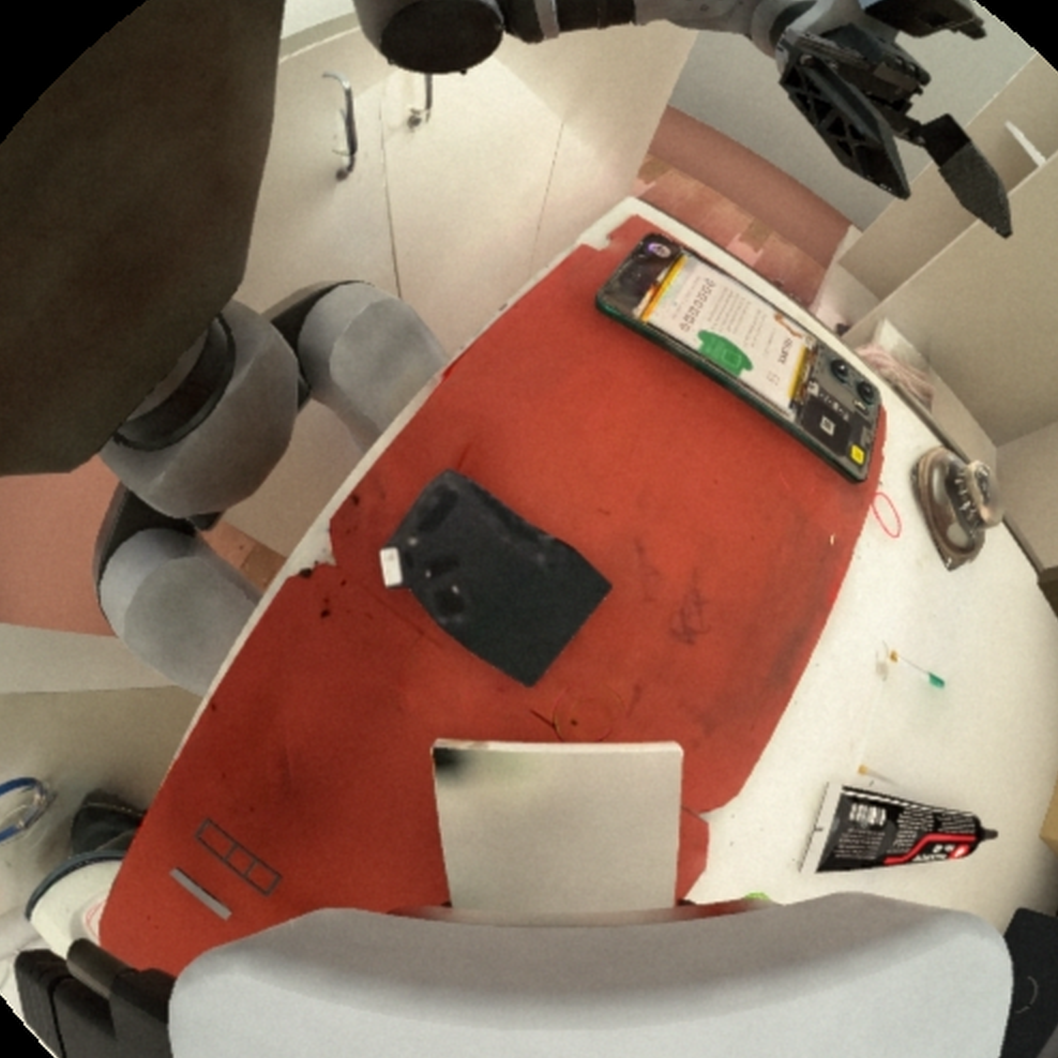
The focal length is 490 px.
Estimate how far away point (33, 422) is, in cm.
8.6
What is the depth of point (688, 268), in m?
0.21
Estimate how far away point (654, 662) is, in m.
0.18
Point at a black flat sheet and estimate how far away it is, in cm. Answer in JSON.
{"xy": [502, 596], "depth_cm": 17.3}
